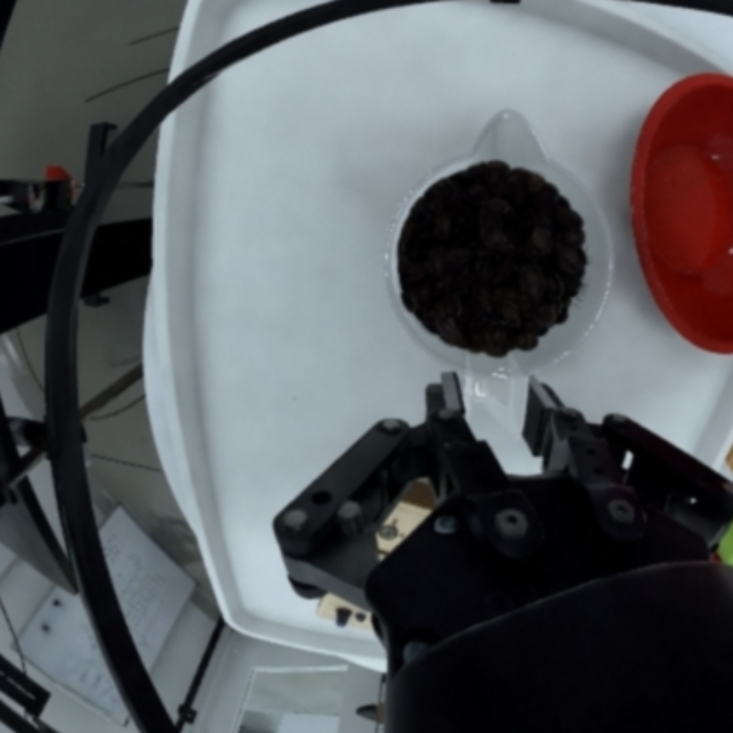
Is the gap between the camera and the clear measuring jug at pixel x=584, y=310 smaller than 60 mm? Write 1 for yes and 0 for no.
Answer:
0
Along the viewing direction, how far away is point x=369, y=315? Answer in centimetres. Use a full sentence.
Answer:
Point x=369, y=315 has a depth from the camera of 23.6 cm.
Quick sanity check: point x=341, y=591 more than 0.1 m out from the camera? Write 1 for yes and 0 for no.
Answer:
0
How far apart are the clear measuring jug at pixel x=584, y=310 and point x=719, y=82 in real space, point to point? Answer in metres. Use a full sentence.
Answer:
The segment joining the clear measuring jug at pixel x=584, y=310 and point x=719, y=82 has a length of 0.163 m.
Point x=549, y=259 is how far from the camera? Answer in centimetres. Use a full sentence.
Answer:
Point x=549, y=259 has a depth from the camera of 13.7 cm.
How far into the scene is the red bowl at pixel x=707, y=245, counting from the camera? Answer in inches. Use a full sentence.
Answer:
From the lens, the red bowl at pixel x=707, y=245 is about 6.9 in away.
